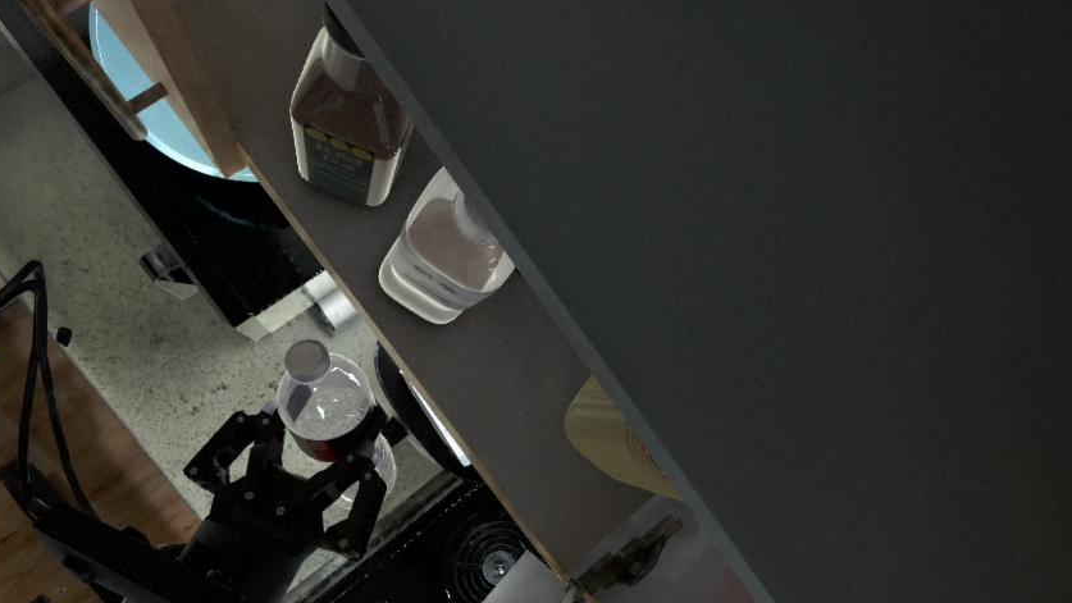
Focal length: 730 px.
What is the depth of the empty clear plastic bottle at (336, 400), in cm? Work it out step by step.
Physical size ≈ 6.4 cm
Opposite edges: (289, 430), (368, 381)
Size in the image = √((368 − 289)² + (430 − 381)²) = 93 px
Depth = focal length × physical size / size in the image = 730 × 6.4 / 93 = 50.2 cm
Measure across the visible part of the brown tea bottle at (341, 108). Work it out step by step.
Physical size ≈ 7.2 cm
Opposite edges: (294, 90), (410, 136)
Size in the image = √((410 − 294)² + (136 − 90)²) = 125 px
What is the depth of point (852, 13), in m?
0.210
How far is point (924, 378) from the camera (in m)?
0.212
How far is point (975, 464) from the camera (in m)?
0.215
